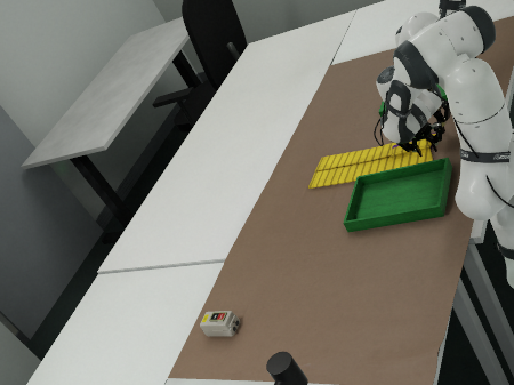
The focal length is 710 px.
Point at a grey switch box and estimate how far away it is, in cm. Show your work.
Location: (230, 321)
Edge pixels: (200, 324), (239, 322)
Size in pixels = sqrt((239 - 200)**2 + (324 - 322)**2) = 39 px
Physical size ~ 11.7 cm
Depth = focal length * physical size / size in pixels = 710 * 11.7 / 39 = 213.0 cm
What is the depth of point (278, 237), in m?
2.293
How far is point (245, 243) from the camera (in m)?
2.347
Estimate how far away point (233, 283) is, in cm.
222.9
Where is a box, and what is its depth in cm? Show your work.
Location: (390, 186)
Edge pixels: (349, 203), (448, 186)
Size in pixels = sqrt((448 - 349)**2 + (203 - 186)**2) = 100 px
Physical size ~ 29.9 cm
Depth = focal length * physical size / size in pixels = 710 * 29.9 / 100 = 212.3 cm
